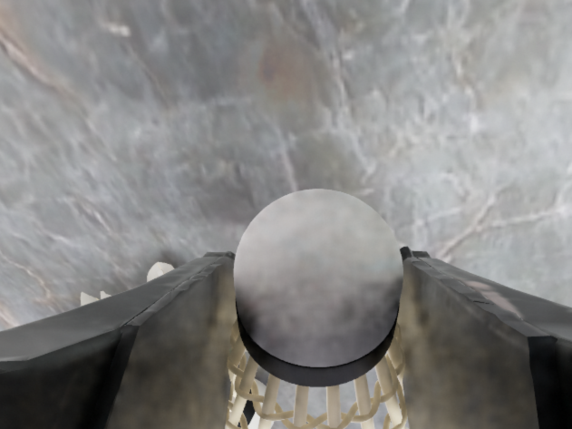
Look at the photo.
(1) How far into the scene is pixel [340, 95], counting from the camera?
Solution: 0.157 m
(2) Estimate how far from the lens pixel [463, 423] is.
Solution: 0.073 m
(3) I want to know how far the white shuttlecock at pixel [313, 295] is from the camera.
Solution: 0.082 m
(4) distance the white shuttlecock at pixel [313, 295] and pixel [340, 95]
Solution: 0.086 m
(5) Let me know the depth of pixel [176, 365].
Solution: 0.075 m
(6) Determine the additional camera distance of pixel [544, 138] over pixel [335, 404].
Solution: 0.058 m
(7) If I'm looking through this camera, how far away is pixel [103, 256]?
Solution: 0.212 m
